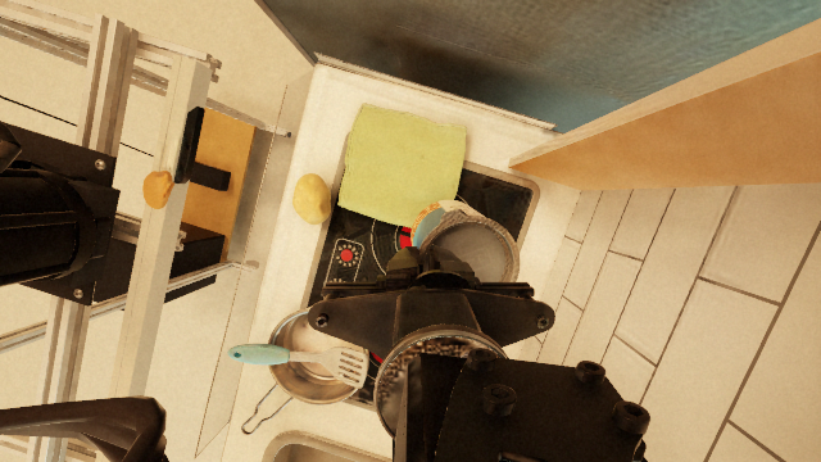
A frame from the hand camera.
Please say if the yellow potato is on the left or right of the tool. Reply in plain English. The side of the gripper that the yellow potato is on is the left.
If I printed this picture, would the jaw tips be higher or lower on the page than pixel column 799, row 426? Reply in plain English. In the picture, the jaw tips appear higher than pixel column 799, row 426.
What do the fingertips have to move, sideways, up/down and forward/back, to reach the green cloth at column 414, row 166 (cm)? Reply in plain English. The hand-frame displacement from the fingertips to the green cloth is 0.4 cm left, 6.3 cm up and 11.1 cm forward.
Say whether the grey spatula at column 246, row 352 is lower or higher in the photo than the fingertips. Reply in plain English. In the photo, the grey spatula at column 246, row 352 appears lower than the fingertips.
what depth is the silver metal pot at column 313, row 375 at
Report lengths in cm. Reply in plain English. The distance between the lens and the silver metal pot at column 313, row 375 is 32.4 cm.
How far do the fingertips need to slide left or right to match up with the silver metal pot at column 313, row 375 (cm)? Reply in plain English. Laterally, the silver metal pot at column 313, row 375 lies away from the gripper tips by 11.1 cm left.
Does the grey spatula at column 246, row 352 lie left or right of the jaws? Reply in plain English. In this image, the grey spatula sits on the gripper's left.
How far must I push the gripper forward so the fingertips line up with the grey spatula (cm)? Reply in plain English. The along-axis distance from the fingertips to the grey spatula works out to 6.8 cm.
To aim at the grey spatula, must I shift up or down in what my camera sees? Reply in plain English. Seen from the hand camera, aiming at the grey spatula calls for a shift down.
